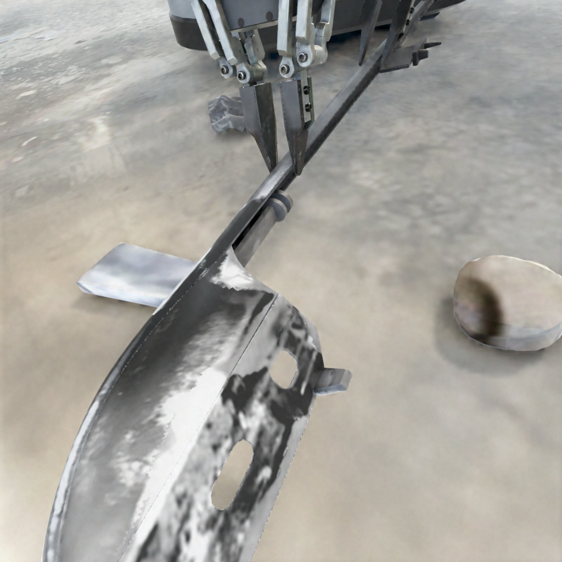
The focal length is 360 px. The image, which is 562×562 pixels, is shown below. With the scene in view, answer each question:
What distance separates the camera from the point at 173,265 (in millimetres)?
330

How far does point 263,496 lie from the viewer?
5.63 inches

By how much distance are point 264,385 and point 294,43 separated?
18.9 cm

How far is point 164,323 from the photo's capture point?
6.90 inches

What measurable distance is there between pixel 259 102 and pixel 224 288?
0.443 feet

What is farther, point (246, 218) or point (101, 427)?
point (246, 218)

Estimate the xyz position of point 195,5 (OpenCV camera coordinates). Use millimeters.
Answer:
(-51, -163, 216)

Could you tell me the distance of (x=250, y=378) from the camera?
15.2cm

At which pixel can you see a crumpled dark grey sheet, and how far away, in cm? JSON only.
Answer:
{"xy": [223, 114], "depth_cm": 55.5}

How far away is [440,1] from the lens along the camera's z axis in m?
0.606

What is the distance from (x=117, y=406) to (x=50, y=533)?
4.4 centimetres

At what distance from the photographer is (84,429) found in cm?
14.4

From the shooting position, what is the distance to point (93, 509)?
0.120 metres

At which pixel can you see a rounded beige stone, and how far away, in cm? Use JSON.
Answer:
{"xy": [499, 284], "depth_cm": 24.5}

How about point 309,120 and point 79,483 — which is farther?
point 309,120

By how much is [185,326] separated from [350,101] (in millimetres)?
299

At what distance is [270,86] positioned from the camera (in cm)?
24.7

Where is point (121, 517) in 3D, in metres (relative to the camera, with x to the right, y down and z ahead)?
(-0.051, 0.076, 0.117)
